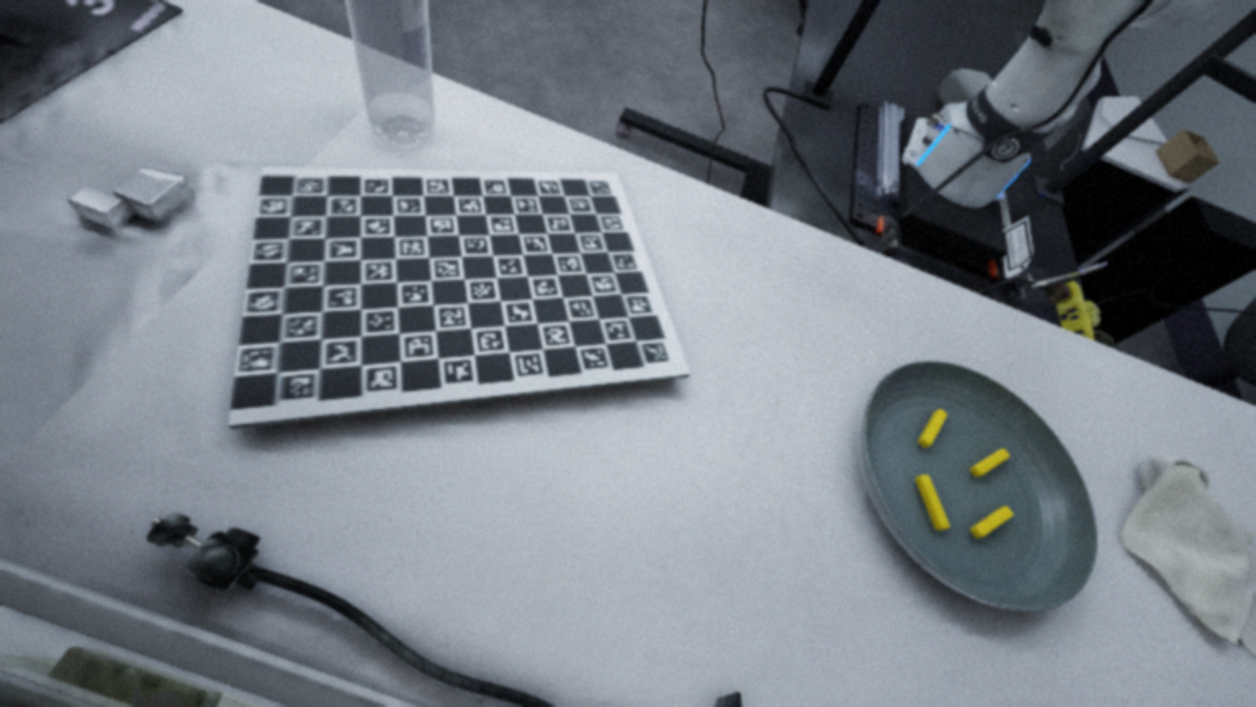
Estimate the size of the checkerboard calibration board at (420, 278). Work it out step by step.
Actual size: about 37.8 cm
Edges: (245, 298), (645, 253)
Apparent size = sqrt((645 - 245)^2 + (298 - 253)^2) = 403 px
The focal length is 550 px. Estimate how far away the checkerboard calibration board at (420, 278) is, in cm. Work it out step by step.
Depth = focal length * actual size / apparent size = 550 * 37.8 / 403 = 51.6 cm
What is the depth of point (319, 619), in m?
0.385
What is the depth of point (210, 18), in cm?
66.0
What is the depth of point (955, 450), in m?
0.587
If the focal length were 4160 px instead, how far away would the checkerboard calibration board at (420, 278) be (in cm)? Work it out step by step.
Depth = focal length * actual size / apparent size = 4160 * 37.8 / 403 = 390.2 cm
